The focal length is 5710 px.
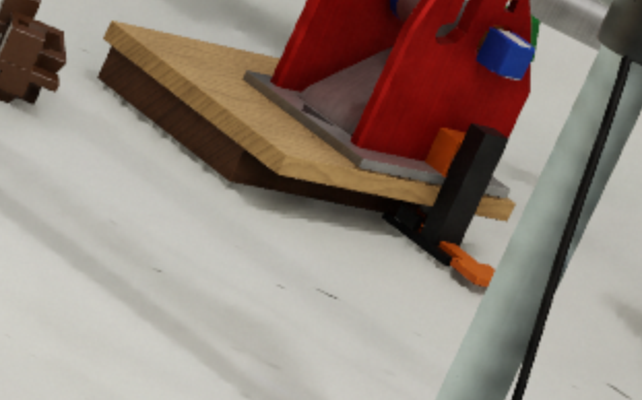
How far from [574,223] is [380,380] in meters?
0.26

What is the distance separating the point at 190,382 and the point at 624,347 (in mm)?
402

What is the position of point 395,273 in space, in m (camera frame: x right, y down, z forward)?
(0.034, 0.033, 2.578)

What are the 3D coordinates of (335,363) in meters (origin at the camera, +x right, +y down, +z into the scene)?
(0.006, 0.069, 2.394)

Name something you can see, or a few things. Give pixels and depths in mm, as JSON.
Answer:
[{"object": "clamp", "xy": [461, 207], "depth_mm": 2630}, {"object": "board", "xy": [190, 110], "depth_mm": 2620}, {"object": "hopper", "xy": [44, 56], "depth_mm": 2567}]

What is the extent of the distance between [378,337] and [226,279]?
73 millimetres

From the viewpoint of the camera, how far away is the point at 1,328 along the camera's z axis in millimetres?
2234

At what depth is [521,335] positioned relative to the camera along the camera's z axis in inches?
85.99

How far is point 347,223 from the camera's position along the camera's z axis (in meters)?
2.62

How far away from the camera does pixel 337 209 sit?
2.64 metres

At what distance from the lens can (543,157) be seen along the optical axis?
292.7 centimetres

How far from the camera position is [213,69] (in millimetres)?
2660

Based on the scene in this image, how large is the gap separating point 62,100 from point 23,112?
0.177 ft

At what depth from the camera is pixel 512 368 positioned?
2.19 metres

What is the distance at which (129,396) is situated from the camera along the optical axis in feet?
7.29
